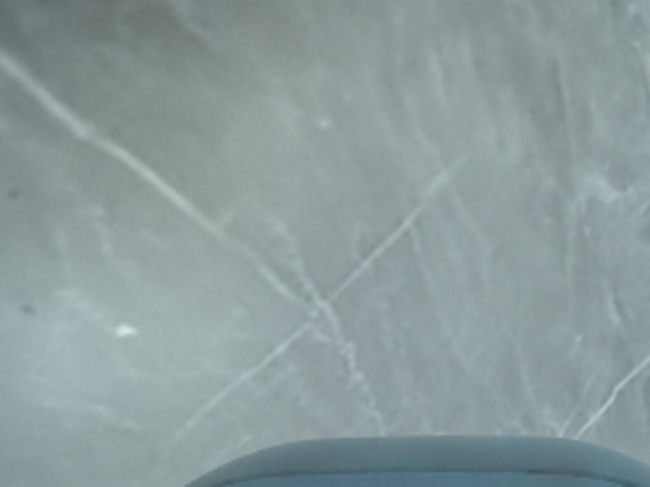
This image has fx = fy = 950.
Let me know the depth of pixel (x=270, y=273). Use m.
0.170 meters
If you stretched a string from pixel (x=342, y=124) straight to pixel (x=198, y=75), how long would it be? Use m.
0.027 meters
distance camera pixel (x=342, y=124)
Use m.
0.165 meters
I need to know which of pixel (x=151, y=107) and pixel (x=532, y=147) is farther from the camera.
Pixel (x=532, y=147)
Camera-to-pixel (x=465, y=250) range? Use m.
0.191 meters
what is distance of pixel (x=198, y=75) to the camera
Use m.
0.150 meters
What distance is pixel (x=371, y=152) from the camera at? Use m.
0.170 meters
